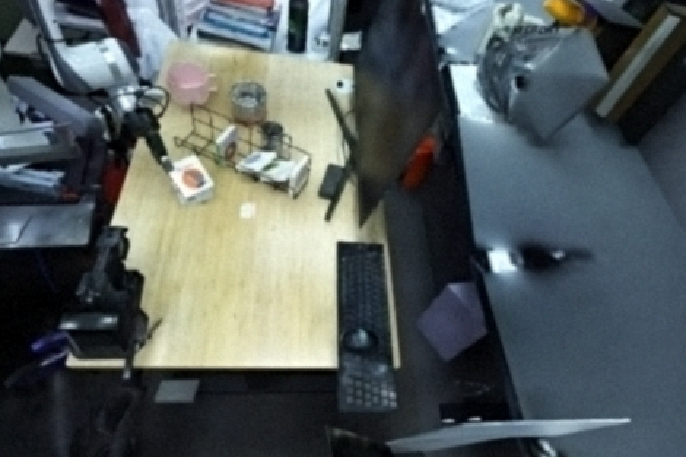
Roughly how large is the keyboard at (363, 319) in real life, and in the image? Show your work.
True size ~ 43.4 cm
Endpoints: (360, 242), (368, 413)
Size in the image = sqrt((368 - 360)**2 + (413 - 242)**2) = 171 px
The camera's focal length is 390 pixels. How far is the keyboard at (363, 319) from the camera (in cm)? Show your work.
Depth = focal length * true size / size in the image = 390 * 43.4 / 171 = 99.0 cm
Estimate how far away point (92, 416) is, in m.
1.464
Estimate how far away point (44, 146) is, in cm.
68.1
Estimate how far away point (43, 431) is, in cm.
141.4
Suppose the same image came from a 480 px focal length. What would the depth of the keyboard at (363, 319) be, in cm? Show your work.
Depth = focal length * true size / size in the image = 480 * 43.4 / 171 = 121.8 cm
